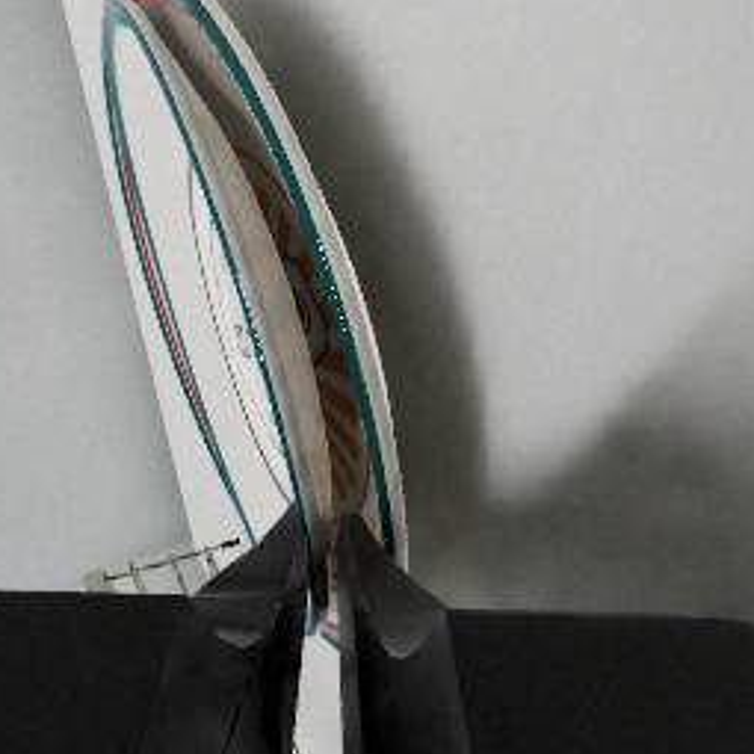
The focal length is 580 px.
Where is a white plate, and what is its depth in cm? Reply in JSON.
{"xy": [217, 326], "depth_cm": 23.8}
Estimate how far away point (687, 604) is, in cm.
8.3
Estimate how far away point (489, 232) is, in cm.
9.3
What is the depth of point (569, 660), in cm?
3.1
